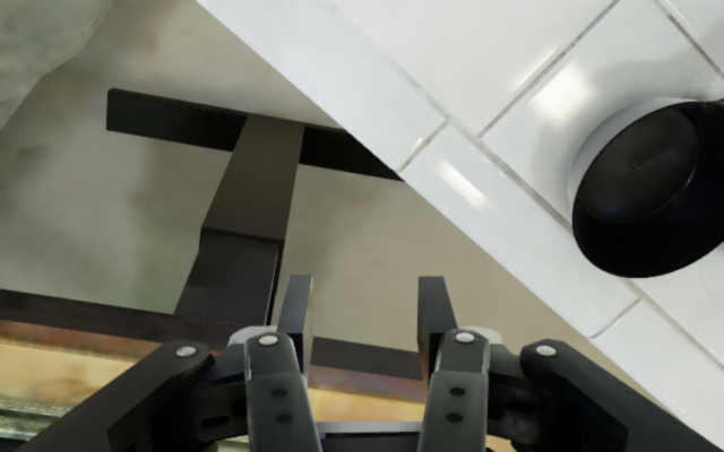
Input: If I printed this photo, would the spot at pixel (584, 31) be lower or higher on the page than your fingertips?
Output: The spot at pixel (584, 31) is higher in the photo.
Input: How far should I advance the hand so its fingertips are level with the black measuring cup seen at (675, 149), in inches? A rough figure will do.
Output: Projected onto the approach axis, the distance from the fingertips to the black measuring cup seen at (675, 149) comes to 6 inches.
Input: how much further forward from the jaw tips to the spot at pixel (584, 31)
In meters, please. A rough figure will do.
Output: The spot at pixel (584, 31) lies ahead of the gripper tips, along the gripper axis, by 0.15 meters.
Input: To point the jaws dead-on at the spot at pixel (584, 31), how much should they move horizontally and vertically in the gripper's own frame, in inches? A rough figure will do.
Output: In the gripper's own frame, pointing the fingers straight at the spot at pixel (584, 31) calls for a shift of 4 inches to the right and 3 inches up.
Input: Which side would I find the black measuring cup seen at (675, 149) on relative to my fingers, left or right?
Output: Relative to my fingers, the black measuring cup seen at (675, 149) is on my right.
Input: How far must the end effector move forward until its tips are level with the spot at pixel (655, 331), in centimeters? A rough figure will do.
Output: Ignoring sideways offset, the spot at pixel (655, 331) is ahead of the fingertips along the gripper's pointing direction by 17 centimeters.
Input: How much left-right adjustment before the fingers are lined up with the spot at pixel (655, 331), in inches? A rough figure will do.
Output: Lining my fingers up with the spot at pixel (655, 331) takes a sideways move of 7 inches to the right.
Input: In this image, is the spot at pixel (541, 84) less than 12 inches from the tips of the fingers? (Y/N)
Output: Y
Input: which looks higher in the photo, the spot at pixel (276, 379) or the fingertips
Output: In the photo, the fingertips appear higher than the spot at pixel (276, 379).
